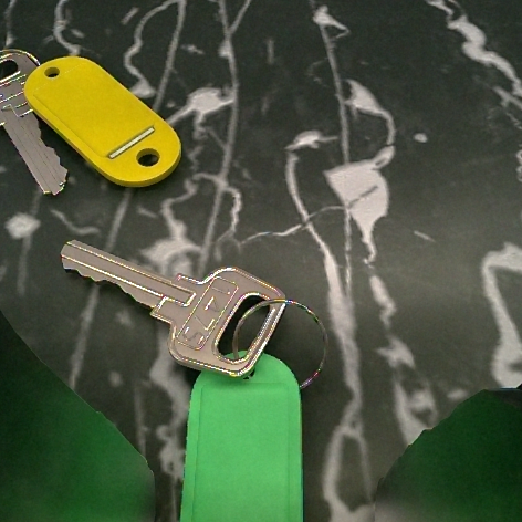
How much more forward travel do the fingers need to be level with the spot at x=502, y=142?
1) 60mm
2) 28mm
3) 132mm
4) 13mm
1

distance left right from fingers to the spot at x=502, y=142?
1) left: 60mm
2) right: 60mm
2

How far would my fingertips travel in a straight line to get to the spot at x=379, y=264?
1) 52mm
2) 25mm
1

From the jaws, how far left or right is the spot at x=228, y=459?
left: 6mm

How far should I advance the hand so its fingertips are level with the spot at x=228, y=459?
5mm

